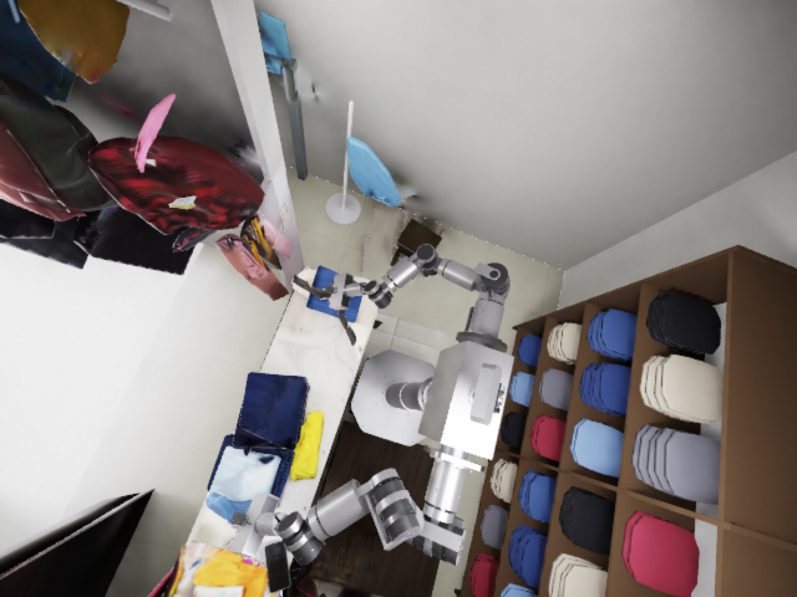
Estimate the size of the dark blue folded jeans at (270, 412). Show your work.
Real size: about 22.9 cm
Opposite edges: (265, 440), (278, 374)
Size in pixels = sqrt((278 - 265)^2 + (440 - 374)^2) = 67 px
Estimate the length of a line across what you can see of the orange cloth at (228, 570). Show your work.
Real size: about 24.1 cm
Opposite edges: (204, 565), (267, 580)
Size in pixels = sqrt((267 - 204)^2 + (580 - 565)^2) = 65 px
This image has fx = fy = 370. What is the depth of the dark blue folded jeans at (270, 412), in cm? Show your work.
Distance = focal length * real size / size in pixels = 370 * 22.9 / 67 = 126.5 cm
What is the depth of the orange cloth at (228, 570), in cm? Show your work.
Distance = focal length * real size / size in pixels = 370 * 24.1 / 65 = 137.2 cm
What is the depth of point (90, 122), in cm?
163.4
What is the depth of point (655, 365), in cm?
166.9
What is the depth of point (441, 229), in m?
3.32
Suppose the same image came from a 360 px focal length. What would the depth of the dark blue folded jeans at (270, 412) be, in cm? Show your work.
Distance = focal length * real size / size in pixels = 360 * 22.9 / 67 = 123.0 cm
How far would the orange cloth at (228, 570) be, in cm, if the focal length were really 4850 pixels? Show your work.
Distance = focal length * real size / size in pixels = 4850 * 24.1 / 65 = 1798.2 cm
